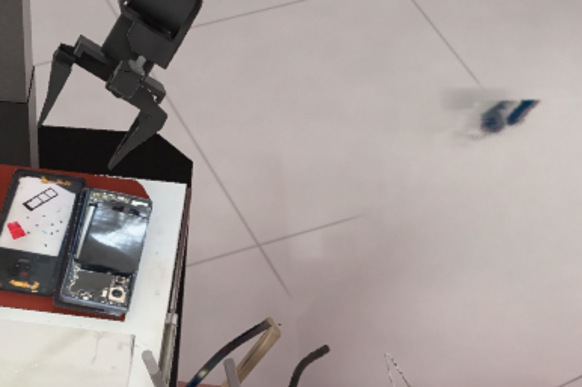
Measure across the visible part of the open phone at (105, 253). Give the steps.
Physical size ≈ 8.4 cm
Edges: (64, 244), (140, 261)
Apparent size = sqrt((140 - 64)^2 + (261 - 244)^2) = 78 px
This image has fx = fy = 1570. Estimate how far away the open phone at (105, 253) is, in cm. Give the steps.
Distance = focal length * physical size / apparent size = 1570 * 8.4 / 78 = 169.1 cm
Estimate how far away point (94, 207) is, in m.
1.72
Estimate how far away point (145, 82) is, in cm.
160.6
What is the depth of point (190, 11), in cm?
158.6
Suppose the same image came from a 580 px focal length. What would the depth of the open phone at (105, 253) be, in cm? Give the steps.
Distance = focal length * physical size / apparent size = 580 * 8.4 / 78 = 62.5 cm
